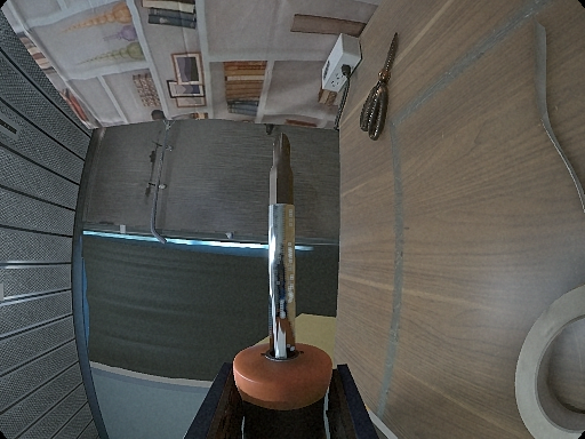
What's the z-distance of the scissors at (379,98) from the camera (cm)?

The scissors at (379,98) sits about 35.9 cm away.

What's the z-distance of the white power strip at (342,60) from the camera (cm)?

The white power strip at (342,60) sits about 43.8 cm away.

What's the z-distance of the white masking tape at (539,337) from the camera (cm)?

The white masking tape at (539,337) sits about 9.1 cm away.

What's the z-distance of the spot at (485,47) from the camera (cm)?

The spot at (485,47) sits about 15.2 cm away.

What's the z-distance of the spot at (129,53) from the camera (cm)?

The spot at (129,53) sits about 40.1 cm away.

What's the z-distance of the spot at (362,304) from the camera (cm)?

The spot at (362,304) sits about 40.2 cm away.

